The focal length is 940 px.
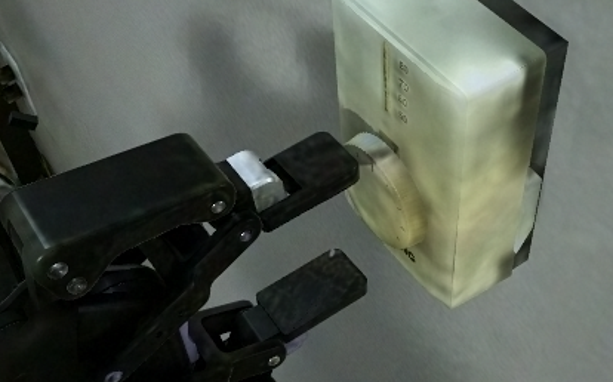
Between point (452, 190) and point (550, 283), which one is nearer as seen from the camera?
point (452, 190)

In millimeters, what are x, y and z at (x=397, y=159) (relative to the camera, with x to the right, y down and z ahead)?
(31, -11, 317)

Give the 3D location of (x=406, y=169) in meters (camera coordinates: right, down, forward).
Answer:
(0.034, -0.007, 0.316)

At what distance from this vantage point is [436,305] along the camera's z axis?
466mm

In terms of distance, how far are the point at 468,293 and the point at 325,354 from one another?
0.379 m

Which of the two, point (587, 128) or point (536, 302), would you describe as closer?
point (587, 128)

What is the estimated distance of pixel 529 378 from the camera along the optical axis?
0.413m

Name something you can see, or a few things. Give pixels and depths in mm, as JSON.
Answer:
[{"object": "thermostat dial", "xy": [387, 178], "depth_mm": 315}]

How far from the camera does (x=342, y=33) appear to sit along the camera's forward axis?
0.308 metres

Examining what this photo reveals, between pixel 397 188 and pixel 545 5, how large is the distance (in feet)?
0.256

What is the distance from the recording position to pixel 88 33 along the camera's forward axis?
2.929 ft

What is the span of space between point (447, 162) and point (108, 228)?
106mm

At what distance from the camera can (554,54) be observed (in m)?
0.274

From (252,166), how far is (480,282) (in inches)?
4.28

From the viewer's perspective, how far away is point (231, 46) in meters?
0.544

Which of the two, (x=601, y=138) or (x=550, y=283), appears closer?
(x=601, y=138)

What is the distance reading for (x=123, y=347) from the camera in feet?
0.907

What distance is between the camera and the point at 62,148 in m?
1.546
